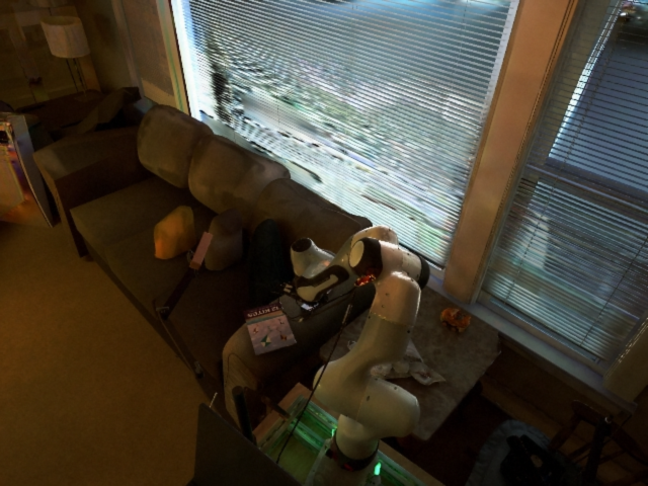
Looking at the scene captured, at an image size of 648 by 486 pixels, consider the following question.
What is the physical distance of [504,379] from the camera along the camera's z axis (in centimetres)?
214.2

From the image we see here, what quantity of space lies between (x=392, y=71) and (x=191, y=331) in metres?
1.43

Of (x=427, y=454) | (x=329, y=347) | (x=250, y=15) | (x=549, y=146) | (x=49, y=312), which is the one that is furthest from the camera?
(x=49, y=312)

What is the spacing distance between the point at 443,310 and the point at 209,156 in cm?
152.5

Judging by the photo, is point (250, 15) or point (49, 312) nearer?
point (250, 15)

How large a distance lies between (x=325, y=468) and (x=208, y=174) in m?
1.80

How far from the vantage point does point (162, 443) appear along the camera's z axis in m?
2.02

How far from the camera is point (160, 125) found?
2713mm

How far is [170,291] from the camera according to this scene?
2161mm

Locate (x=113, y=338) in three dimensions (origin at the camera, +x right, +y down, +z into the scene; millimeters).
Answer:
(-1186, 540, 2460)

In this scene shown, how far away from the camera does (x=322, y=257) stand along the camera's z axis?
1.43 meters

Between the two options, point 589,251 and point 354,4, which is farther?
point 354,4

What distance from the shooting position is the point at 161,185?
9.420 ft

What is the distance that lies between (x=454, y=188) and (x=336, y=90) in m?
0.73

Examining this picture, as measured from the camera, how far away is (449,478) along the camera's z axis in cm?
196.4

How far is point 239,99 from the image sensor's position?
2.75 metres

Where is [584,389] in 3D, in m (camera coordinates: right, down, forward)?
(1.083, 0.608, 1.809)

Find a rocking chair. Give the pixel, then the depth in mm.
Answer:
(560,439), 1550 mm

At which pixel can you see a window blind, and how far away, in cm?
(566, 320), 175.3 cm
